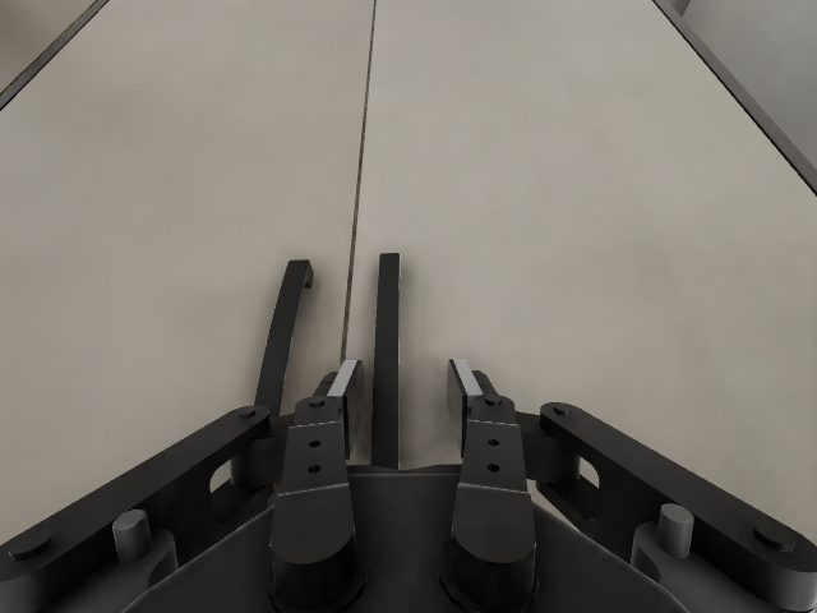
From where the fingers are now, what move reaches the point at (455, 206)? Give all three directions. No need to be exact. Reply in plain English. Roughly 1 inch to the right, 3 inches up and 4 inches forward.
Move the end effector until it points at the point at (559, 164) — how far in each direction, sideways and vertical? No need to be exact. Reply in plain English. The offset is 4 inches to the right and 4 inches up.
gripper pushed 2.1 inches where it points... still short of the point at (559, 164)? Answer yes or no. yes
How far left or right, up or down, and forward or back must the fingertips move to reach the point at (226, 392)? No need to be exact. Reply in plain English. The point at (226, 392) is 3 inches to the left, 0 inches down and 1 inch forward.
